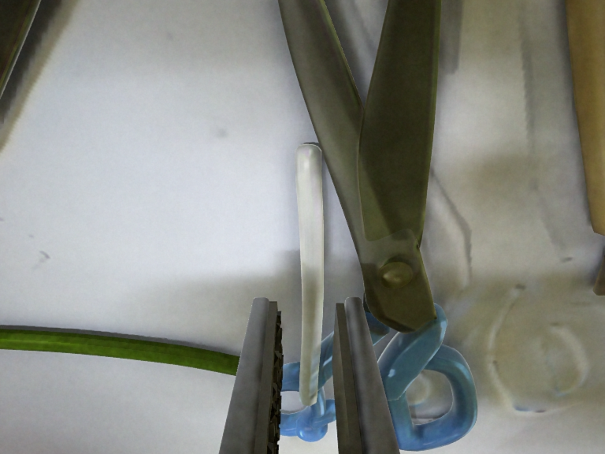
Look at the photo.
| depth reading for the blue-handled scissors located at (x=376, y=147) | 0.088 m. |
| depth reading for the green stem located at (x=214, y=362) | 0.141 m. |
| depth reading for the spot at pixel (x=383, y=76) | 0.079 m. |
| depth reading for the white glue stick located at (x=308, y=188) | 0.097 m. |
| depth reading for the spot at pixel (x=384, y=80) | 0.079 m. |
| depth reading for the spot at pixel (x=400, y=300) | 0.117 m. |
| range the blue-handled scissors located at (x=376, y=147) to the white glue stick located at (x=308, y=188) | 0.020 m. |
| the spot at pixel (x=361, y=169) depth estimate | 0.091 m. |
